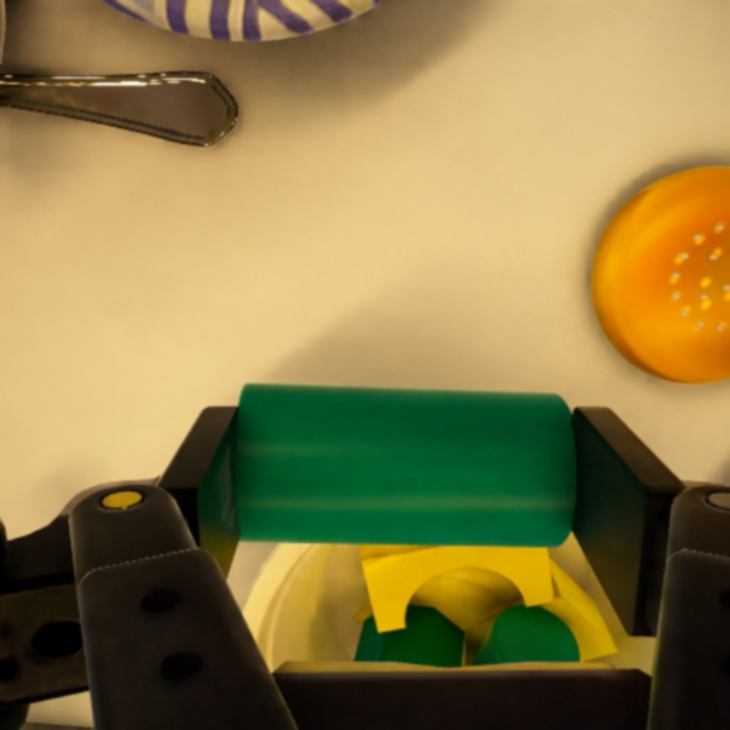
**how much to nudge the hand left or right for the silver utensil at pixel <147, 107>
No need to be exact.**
8 cm to the left.

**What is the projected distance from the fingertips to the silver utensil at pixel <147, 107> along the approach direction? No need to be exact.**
12 cm.

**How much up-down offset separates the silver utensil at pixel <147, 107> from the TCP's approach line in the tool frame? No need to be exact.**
7 cm up.

